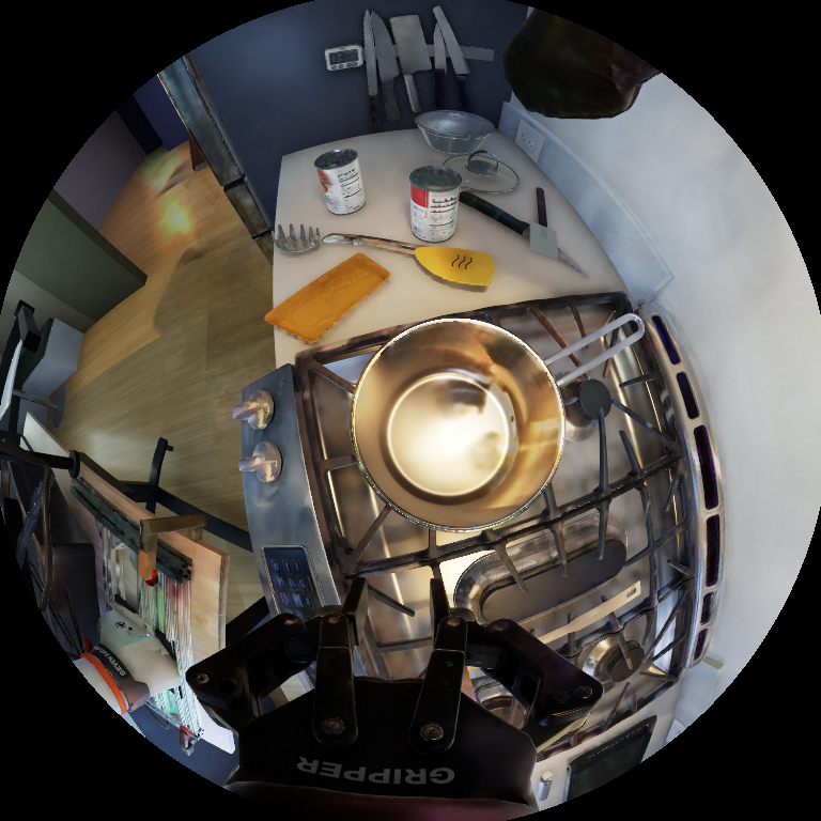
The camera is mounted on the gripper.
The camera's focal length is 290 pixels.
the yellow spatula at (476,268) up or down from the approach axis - up
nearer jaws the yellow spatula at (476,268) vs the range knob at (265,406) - the range knob
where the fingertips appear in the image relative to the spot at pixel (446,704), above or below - above
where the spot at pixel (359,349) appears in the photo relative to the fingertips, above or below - above
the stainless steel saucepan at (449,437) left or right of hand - right
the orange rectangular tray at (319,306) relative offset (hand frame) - 12.9 centimeters to the left, then 26.5 centimeters up, then 25.1 centimeters forward
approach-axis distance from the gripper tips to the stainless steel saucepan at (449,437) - 16.6 centimeters
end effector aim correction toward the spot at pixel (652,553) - 34.8 centimeters to the right, then 9.5 centimeters down
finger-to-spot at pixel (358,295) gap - 38.3 centimeters
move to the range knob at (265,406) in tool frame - 17.4 centimeters to the left, then 11.2 centimeters up, then 18.7 centimeters forward
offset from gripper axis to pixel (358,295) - 6.9 centimeters to the left, then 27.9 centimeters up
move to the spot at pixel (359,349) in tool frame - 5.8 centimeters to the left, then 18.7 centimeters up, then 21.7 centimeters forward
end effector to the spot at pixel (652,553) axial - 13.3 centimeters
